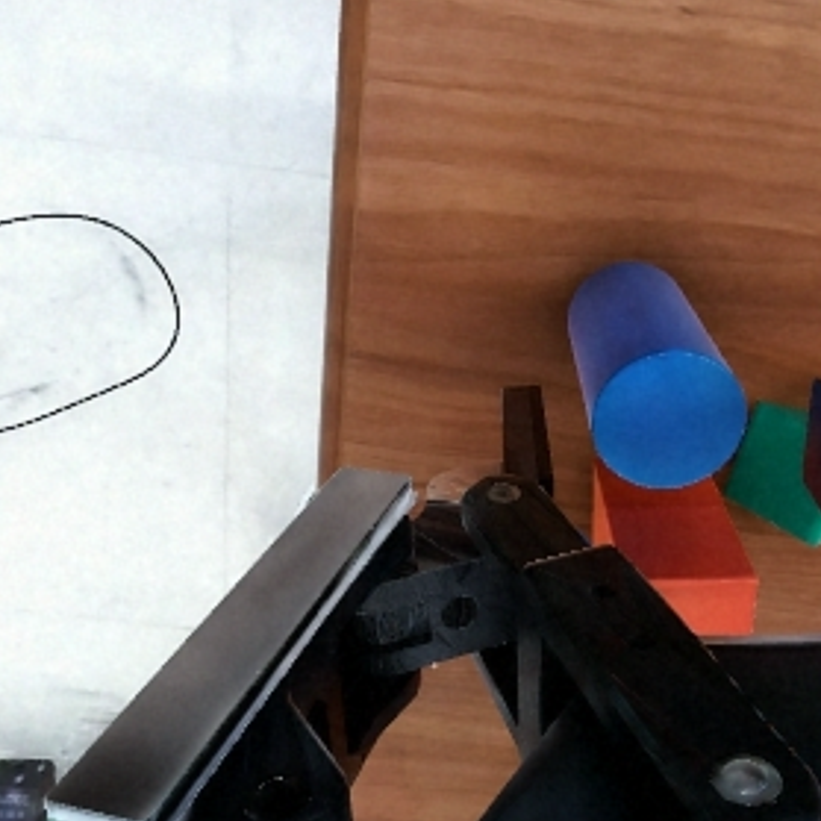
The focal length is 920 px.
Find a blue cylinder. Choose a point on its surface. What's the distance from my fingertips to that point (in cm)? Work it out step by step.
Where the fingertips would meet: at (671, 423), depth ≈ 17.2 cm
Blue cylinder: at (631, 328), depth ≈ 18.5 cm
Forward = object depth - fingertip depth = 18.5 - 17.2 = 1.3 cm
Right of the fingertips ≈ -0.6 cm
Down from the fingertips ≈ -1.9 cm
Distance = sqrt(forward^2 + right^2 + down^2) = sqrt(1.3^2 + (-0.6)^2 + (-1.9)^2) = 2.4 cm
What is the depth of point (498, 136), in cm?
21.4
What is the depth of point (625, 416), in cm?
17.5
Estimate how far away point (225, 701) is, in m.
0.083
